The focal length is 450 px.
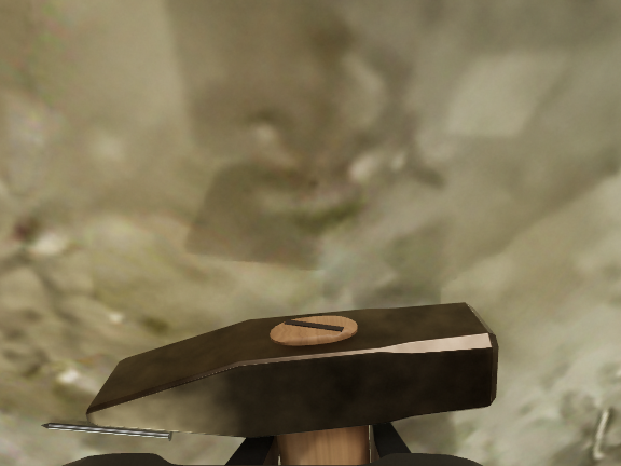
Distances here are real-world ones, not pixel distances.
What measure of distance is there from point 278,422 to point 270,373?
1.5 centimetres

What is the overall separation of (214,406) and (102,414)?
27mm

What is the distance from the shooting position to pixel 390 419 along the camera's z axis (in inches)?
4.69

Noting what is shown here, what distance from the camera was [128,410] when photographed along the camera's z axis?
116 millimetres

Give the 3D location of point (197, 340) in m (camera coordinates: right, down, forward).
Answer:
(-0.032, 0.031, 0.133)

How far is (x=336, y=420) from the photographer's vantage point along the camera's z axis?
11.9 centimetres

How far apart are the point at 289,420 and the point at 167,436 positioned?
0.089m

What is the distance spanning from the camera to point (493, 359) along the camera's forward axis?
0.115 meters

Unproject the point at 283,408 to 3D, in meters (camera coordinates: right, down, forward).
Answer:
(-0.007, 0.045, 0.117)

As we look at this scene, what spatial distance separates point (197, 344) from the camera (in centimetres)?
13.0

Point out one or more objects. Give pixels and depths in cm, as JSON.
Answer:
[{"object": "loose nail", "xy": [165, 434], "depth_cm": 18.4}, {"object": "hammer", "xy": [356, 383], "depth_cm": 11.6}]

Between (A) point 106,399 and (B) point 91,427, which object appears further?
(B) point 91,427

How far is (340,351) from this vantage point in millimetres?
114

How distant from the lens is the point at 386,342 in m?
0.115

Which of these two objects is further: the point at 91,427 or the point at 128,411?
the point at 91,427

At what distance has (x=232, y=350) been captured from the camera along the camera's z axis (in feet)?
0.395
